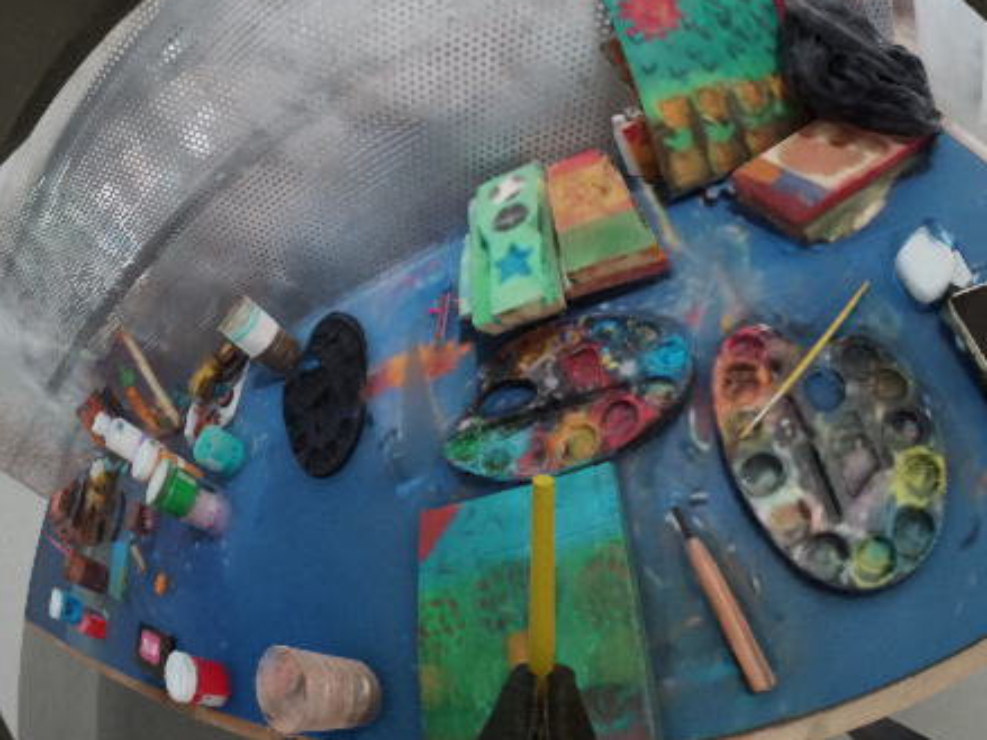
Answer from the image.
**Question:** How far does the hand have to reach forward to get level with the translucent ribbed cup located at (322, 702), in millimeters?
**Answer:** About 98mm, forward only.

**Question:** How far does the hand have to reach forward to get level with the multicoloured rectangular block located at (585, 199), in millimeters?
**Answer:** About 420mm, forward only.

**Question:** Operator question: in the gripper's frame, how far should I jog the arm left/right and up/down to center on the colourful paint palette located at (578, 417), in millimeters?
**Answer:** The gripper should go 19mm to the right and 46mm down.

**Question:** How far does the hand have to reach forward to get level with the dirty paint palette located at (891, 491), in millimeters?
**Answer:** About 142mm, forward only.

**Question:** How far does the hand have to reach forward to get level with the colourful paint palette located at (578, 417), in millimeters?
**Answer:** About 269mm, forward only.

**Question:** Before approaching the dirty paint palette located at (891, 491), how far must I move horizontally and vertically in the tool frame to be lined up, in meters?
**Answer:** Move 0.212m to the right and 0.049m down.

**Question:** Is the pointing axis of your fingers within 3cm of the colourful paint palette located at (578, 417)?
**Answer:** No

